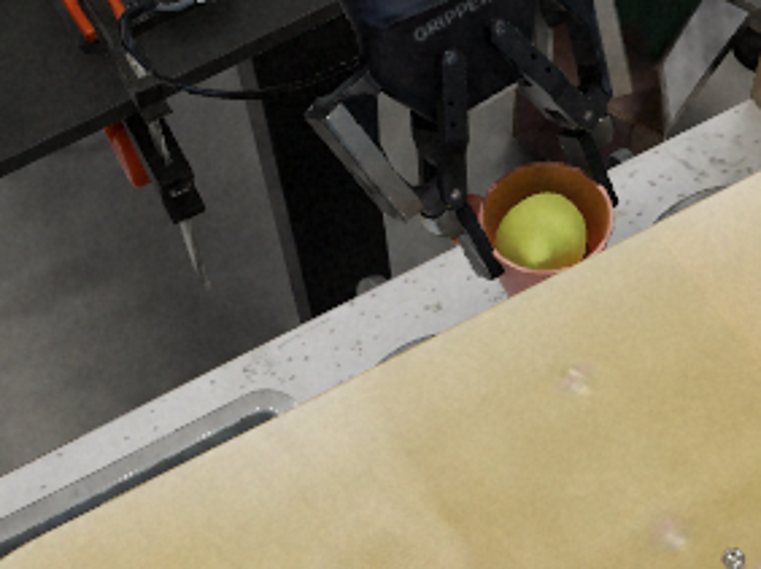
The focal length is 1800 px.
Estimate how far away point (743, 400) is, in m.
0.630
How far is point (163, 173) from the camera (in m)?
1.065
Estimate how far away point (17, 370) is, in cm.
175.2
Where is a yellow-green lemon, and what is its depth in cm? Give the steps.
Pixel: (559, 233)
Edges: (496, 231), (585, 231)
Apparent span = 585 - 496 = 89 px
Actual span ≈ 3.8 cm
Depth = focal length * actual span / apparent span = 1800 * 3.8 / 89 = 76.9 cm
